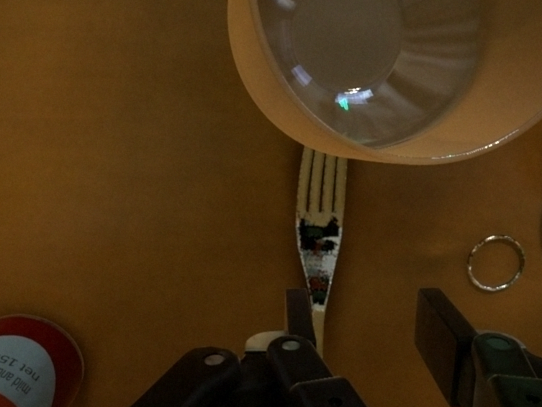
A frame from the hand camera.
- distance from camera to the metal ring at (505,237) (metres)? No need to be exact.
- 0.23 metres
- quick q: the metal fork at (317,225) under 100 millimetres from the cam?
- no
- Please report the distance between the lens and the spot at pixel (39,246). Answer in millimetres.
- 226 millimetres
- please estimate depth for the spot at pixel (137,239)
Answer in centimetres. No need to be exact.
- 23 centimetres
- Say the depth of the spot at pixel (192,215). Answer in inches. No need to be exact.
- 9 inches
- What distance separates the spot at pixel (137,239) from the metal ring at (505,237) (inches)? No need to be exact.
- 7 inches
